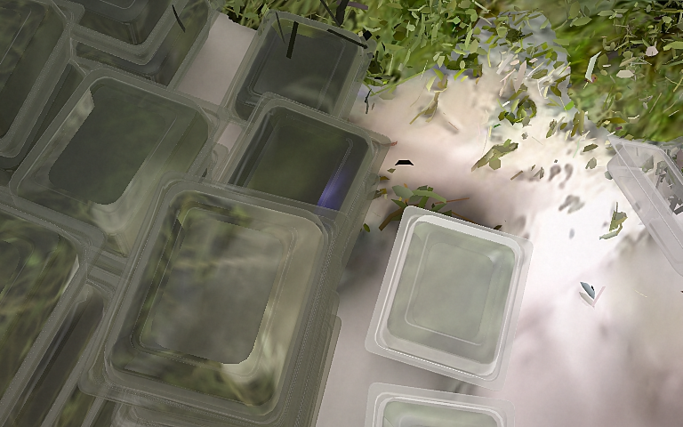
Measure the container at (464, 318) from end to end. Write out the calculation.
Real span ≈ 12.2 cm
Edge pixels: (431, 371), (476, 224)
Span in pixels = √((476 − 431)² + (371 − 224)²) = 154 px
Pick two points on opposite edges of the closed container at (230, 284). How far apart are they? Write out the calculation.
Real span ≈ 12.9 cm
Edge pixels: (181, 420), (245, 187)
Span in pixels = √((245 − 181)² + (420 − 187)²) = 242 px
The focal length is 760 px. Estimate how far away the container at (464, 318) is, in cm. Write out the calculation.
Distance from the camera = focal length × real span ÷ span in pixels = 760 × 12.2 ÷ 154 = 60.2 cm
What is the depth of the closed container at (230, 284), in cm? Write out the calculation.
Distance from the camera = focal length × real span ÷ span in pixels = 760 × 12.9 ÷ 242 = 40.5 cm
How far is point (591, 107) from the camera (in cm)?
72.7
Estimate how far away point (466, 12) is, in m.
0.744
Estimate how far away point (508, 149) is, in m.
0.707
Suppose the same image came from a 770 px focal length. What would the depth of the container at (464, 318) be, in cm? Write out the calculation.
Distance from the camera = focal length × real span ÷ span in pixels = 770 × 12.2 ÷ 154 = 61.0 cm
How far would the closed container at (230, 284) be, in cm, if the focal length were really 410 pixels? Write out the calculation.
Distance from the camera = focal length × real span ÷ span in pixels = 410 × 12.9 ÷ 242 = 21.9 cm
